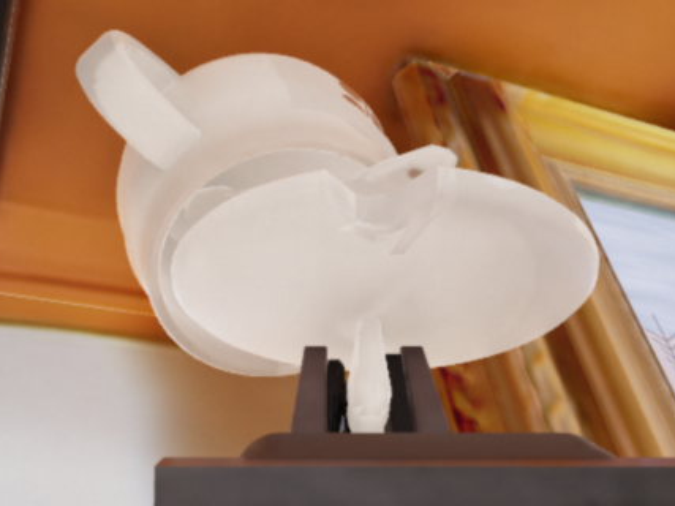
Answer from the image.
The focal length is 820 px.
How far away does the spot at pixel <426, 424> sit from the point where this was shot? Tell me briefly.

About 11.9 cm.

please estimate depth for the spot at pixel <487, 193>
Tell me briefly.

11.8 cm from the camera.

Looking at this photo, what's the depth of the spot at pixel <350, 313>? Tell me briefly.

13.9 cm, roughly.

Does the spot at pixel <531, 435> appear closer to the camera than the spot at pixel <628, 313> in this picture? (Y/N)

Y.

